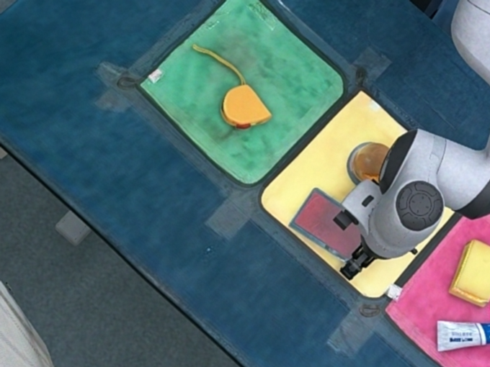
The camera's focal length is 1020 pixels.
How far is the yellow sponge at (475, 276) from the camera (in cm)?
179.8
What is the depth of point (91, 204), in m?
1.745
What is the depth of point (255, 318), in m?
1.736
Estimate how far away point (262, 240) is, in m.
1.771
